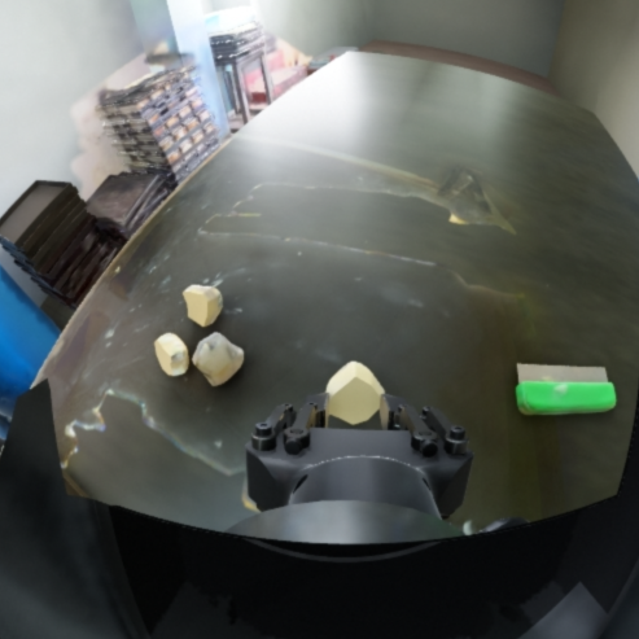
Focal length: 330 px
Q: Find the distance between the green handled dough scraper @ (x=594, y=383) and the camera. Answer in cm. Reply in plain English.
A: The green handled dough scraper @ (x=594, y=383) appears at a camera distance of 25.3 cm.
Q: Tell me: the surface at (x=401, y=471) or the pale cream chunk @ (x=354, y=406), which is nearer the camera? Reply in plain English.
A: In this photo, of the surface at (x=401, y=471) and the pale cream chunk @ (x=354, y=406), the one closer to the camera is the surface at (x=401, y=471).
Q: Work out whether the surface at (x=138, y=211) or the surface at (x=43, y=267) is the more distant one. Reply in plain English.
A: Of the surface at (x=138, y=211) and the surface at (x=43, y=267), the one with the larger depth is the surface at (x=138, y=211).
